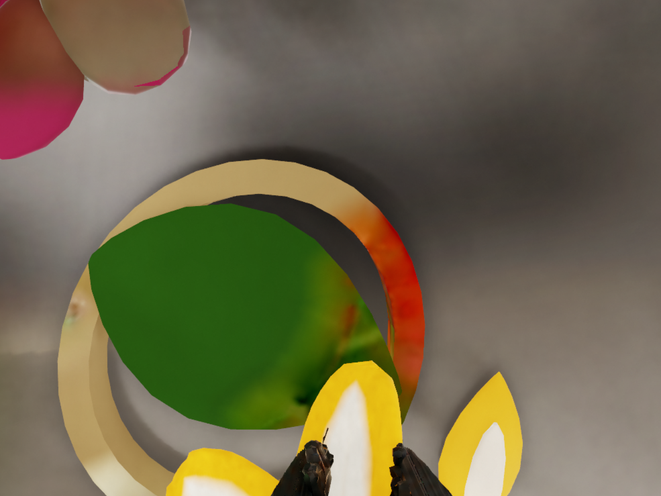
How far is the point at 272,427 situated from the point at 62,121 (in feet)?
0.289

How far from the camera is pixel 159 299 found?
130 millimetres

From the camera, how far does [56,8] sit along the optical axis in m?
0.072

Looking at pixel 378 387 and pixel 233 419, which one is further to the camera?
pixel 233 419

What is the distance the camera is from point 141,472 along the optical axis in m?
0.141

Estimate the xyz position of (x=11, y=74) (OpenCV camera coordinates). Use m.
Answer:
(-0.037, -0.020, 0.070)

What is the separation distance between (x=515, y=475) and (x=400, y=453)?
0.268 ft

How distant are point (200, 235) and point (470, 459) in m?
0.085

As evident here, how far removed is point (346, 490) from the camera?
0.090 meters

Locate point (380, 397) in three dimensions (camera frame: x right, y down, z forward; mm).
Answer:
(8, 22, 89)

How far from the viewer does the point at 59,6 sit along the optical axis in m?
0.072

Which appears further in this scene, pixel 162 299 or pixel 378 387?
pixel 162 299

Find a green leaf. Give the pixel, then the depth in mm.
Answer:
(194, 301), 130 mm

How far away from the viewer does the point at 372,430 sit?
8.9 cm

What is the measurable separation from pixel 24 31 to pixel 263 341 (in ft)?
0.262

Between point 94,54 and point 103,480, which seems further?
point 103,480

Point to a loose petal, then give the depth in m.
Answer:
(473, 471), 0.146 m

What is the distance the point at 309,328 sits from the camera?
132 millimetres

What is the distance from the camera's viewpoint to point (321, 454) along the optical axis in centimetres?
8.4

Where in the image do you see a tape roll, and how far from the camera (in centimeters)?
[409,309], 13.4 centimeters
